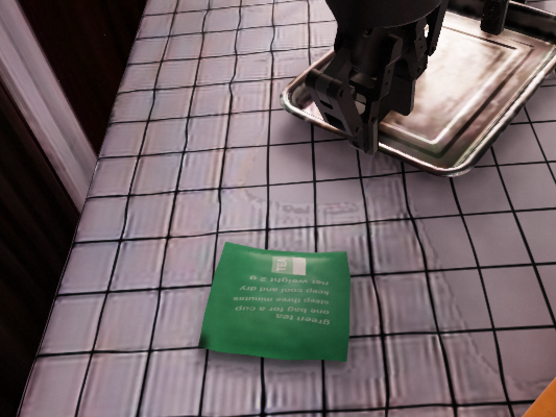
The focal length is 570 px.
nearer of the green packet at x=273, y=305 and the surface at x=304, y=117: The green packet at x=273, y=305
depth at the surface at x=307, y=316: 38.3 centimeters
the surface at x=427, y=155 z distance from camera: 47.1 centimeters
